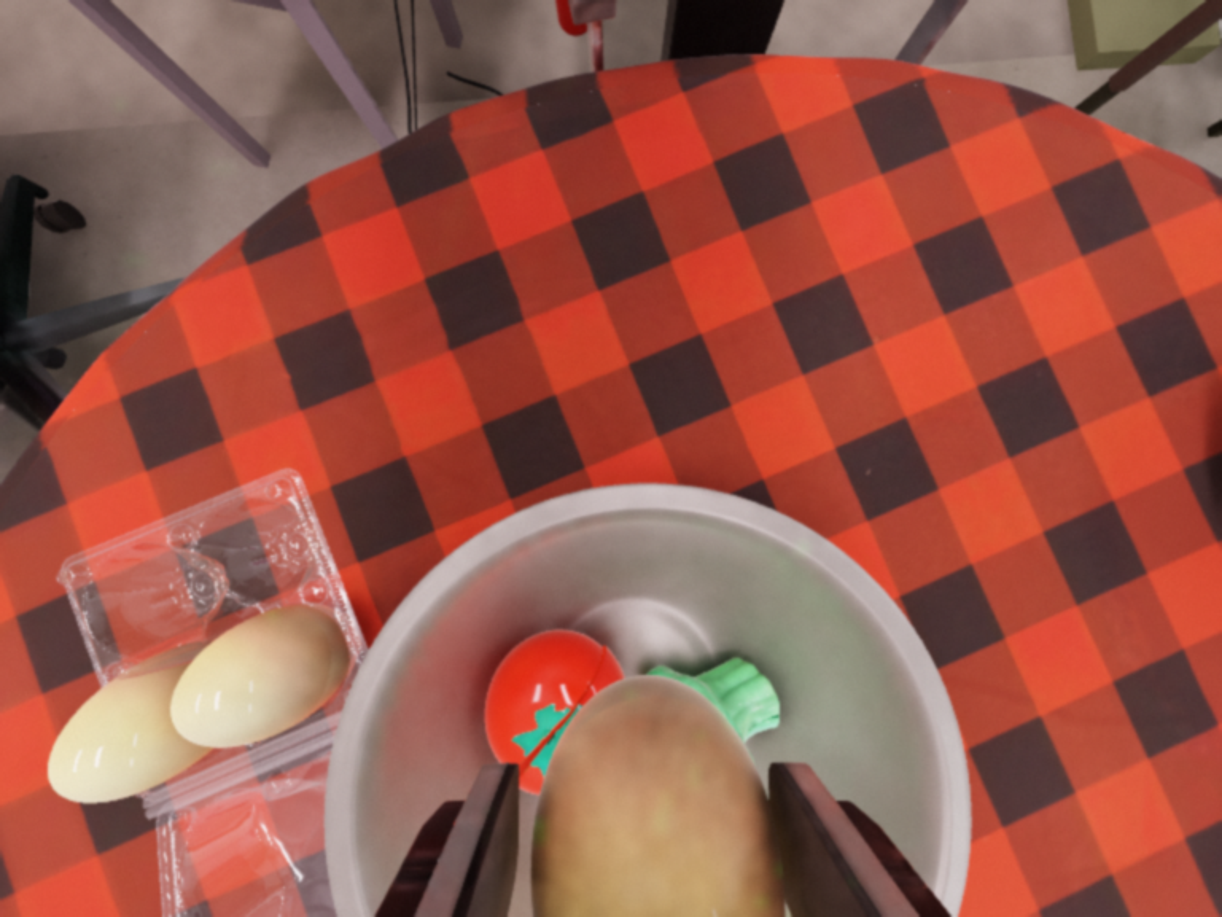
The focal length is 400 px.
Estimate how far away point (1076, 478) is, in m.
0.20
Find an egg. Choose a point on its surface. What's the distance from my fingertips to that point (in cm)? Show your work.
Where the fingertips would meet: at (641, 798), depth: about 8.1 cm
Egg: at (311, 655), depth: about 15.3 cm
Ahead = object depth - fingertip depth = 15.3 - 8.1 = 7.2 cm
Right of the fingertips: about -12.0 cm
Down from the fingertips: about 0.6 cm
Straight-line distance = sqrt(ahead^2 + right^2 + down^2) = sqrt(7.2^2 + (-12.0)^2 + 0.6^2) = 14.0 cm
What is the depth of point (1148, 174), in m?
0.21
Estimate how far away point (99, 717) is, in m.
0.14
